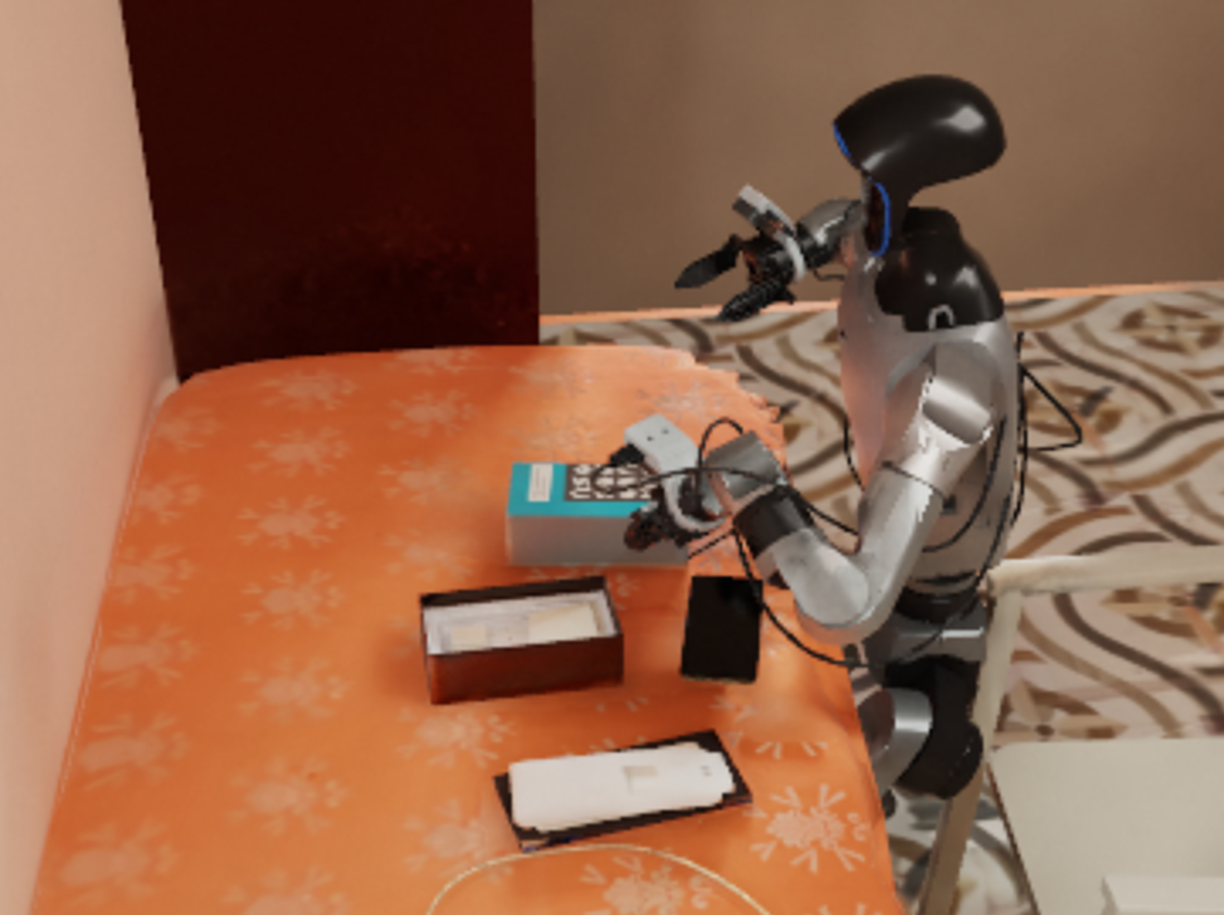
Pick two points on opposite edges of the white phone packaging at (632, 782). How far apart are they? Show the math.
True size ~ 18.7 cm
Endpoints: (512, 795), (728, 773)
Apparent size = sqrt((728 - 512)**2 + (795 - 773)**2) = 217 px
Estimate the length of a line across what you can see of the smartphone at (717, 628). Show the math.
True size ~ 7.0 cm
Endpoints: (685, 626), (758, 631)
Apparent size = sqrt((758 - 685)**2 + (631 - 626)**2) = 73 px
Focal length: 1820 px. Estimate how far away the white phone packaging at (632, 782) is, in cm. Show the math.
Distance from the camera = focal length * true size / apparent size = 1820 * 18.7 / 217 = 156.8 cm
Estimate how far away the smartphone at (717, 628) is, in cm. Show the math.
Distance from the camera = focal length * true size / apparent size = 1820 * 7.0 / 73 = 174.5 cm
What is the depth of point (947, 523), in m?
1.684
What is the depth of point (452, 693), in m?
1.692
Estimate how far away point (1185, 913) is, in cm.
158.7
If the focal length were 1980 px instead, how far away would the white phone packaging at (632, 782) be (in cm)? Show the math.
Distance from the camera = focal length * true size / apparent size = 1980 * 18.7 / 217 = 170.6 cm
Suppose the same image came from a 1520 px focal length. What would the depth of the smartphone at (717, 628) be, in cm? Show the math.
Distance from the camera = focal length * true size / apparent size = 1520 * 7.0 / 73 = 145.8 cm
